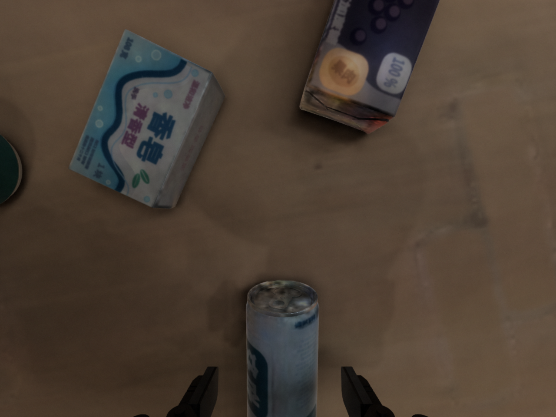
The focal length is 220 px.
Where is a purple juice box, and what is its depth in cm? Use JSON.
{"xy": [375, 62], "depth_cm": 13.3}
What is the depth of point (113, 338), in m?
0.19
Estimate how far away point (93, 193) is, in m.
0.18
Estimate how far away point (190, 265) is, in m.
0.19
